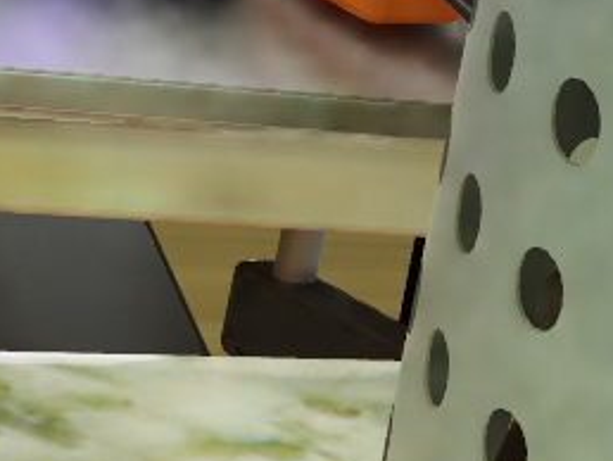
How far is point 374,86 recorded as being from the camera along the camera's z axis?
586 millimetres

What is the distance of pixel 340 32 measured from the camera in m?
0.612

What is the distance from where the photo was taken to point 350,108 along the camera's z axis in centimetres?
58.0

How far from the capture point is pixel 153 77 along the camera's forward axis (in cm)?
57.1

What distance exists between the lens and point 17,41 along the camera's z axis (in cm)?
57.6

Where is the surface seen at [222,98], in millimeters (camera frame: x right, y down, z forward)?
(-15, -24, 573)

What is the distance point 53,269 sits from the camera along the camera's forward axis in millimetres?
1306

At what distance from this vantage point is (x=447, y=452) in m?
0.279

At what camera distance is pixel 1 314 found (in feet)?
4.120

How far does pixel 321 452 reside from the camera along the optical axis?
1.318ft

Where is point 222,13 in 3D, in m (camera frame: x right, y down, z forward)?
(-0.016, -0.042, 0.610)
